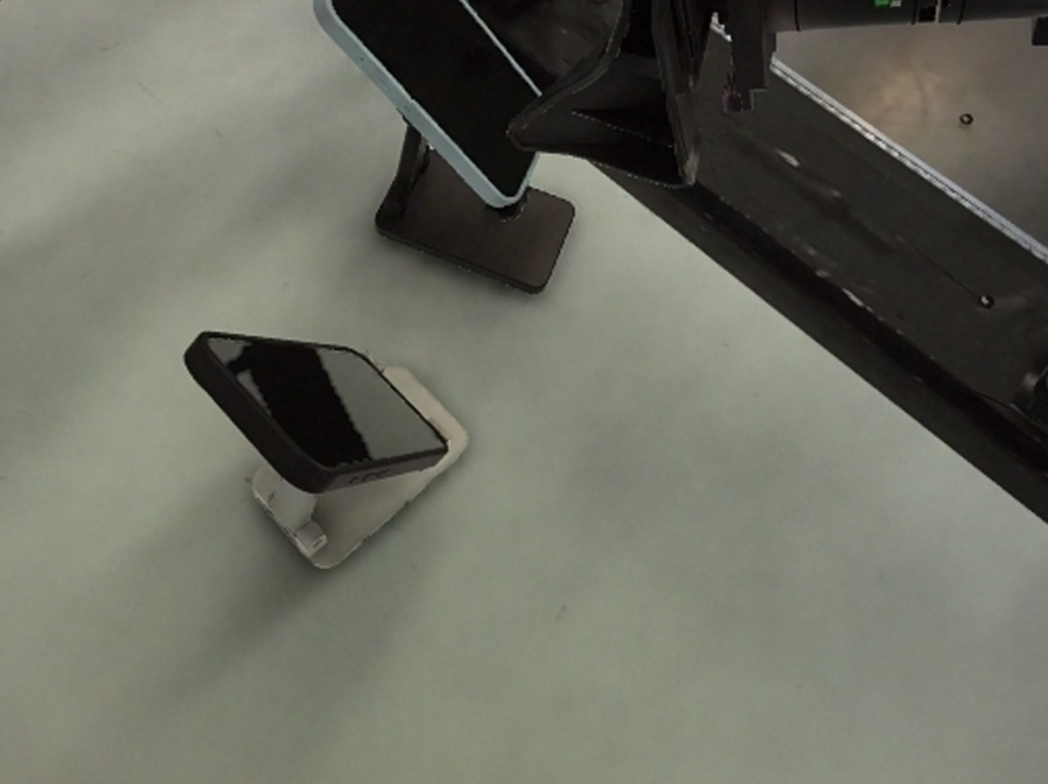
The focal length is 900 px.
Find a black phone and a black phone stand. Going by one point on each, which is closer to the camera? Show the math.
Black phone: pixel (289, 393), depth ≈ 34.9 cm
Black phone stand: pixel (482, 239), depth ≈ 55.8 cm
Depths: 34.9 < 55.8
Closer to the camera: black phone
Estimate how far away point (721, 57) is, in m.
0.650
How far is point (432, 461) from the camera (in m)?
0.422
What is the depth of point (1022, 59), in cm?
67.9
